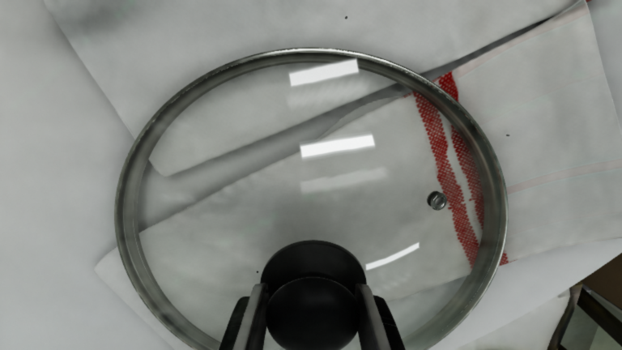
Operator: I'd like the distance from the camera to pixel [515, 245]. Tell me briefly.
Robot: The scene depth at pixel [515, 245] is 15.1cm.
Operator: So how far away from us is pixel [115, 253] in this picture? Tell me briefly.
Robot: The depth of pixel [115, 253] is 15.4cm.
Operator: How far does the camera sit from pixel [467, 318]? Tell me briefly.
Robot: Along the camera's viewing axis, pixel [467, 318] is 18.7cm out.
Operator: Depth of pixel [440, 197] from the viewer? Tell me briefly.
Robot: The distance between the lens and pixel [440, 197] is 11.5cm.
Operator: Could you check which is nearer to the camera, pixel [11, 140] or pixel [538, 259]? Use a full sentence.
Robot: Looking at pixel [11, 140] and pixel [538, 259], the camera sits closer to pixel [11, 140].
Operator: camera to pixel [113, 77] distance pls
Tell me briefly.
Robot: Pixel [113, 77] sits 11.8cm from the camera.
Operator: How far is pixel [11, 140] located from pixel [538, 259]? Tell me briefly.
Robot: A string stretched from pixel [11, 140] to pixel [538, 259] would measure 36.5cm.
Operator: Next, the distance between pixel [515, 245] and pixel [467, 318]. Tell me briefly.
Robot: The straight-line distance between pixel [515, 245] and pixel [467, 318] is 8.2cm.
